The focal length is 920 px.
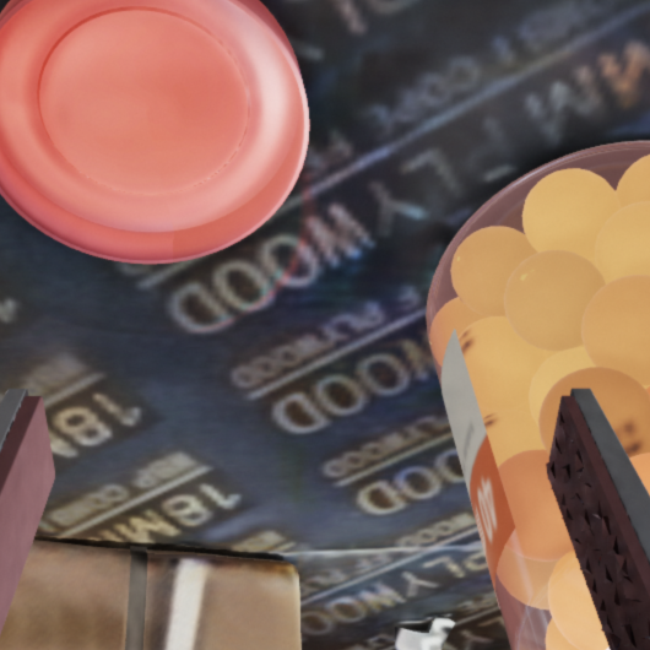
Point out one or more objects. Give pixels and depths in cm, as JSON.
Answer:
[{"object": "white thin stick", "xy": [432, 645], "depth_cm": 64.1}, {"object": "red lid", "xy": [199, 134], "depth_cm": 36.8}]

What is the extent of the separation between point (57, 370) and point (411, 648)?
332 mm

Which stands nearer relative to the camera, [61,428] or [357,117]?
[357,117]

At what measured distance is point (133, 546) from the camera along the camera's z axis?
55.6 cm

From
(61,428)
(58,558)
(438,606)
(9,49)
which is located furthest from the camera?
(438,606)

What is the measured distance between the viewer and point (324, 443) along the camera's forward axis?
0.51 meters

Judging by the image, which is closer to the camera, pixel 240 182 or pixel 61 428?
pixel 240 182

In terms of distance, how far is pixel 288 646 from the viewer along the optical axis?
532mm

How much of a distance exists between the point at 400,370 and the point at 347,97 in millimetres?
162

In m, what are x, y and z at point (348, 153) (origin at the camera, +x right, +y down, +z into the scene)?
(0.010, -0.072, 0.387)

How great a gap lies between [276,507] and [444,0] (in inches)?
12.35

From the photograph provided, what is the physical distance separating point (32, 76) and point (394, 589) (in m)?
0.41

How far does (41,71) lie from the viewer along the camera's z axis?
13.55 inches

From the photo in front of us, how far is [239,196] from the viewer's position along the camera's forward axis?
15.43 inches

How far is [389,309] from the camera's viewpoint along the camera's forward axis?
1.473 ft

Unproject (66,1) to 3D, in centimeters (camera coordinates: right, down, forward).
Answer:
(-9.3, -11.7, 32.7)

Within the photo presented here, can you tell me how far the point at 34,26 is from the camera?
332 mm

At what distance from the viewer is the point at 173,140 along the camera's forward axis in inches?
14.52
